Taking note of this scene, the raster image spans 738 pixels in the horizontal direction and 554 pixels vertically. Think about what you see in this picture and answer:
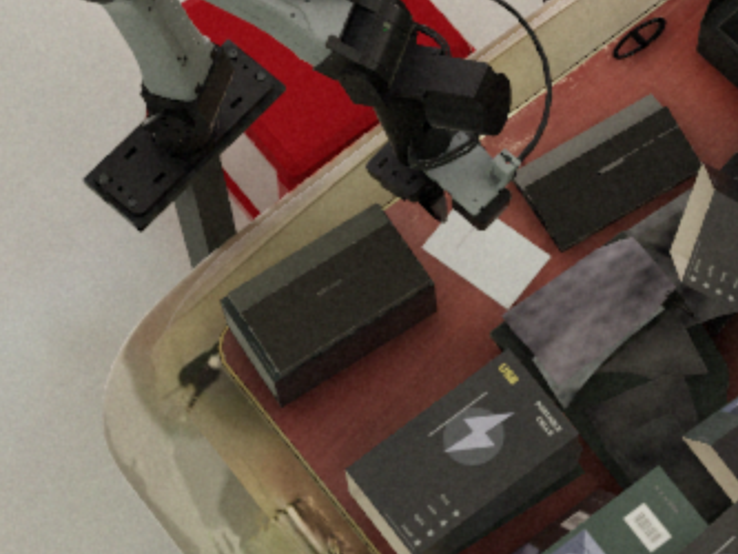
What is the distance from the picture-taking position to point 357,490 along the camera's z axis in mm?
2240

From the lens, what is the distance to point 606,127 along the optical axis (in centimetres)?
249.8

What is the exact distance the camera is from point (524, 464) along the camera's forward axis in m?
2.160

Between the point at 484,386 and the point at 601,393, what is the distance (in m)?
0.218

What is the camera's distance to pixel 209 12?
2977 millimetres

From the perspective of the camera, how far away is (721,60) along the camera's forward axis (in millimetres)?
2502

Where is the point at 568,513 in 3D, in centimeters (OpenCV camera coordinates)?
(18.9, 22.4, 236.7)

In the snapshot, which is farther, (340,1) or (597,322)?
(597,322)

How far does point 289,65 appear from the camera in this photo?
9.670ft

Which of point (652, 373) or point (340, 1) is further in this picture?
point (652, 373)

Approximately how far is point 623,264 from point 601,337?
7.6cm

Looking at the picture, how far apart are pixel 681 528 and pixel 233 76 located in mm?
677

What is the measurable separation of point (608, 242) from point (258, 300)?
13.54 inches

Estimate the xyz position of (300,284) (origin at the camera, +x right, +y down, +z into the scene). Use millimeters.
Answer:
(-65, 7, 2376)

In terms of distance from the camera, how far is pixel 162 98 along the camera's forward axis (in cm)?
236.4

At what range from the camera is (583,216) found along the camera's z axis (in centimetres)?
246.2
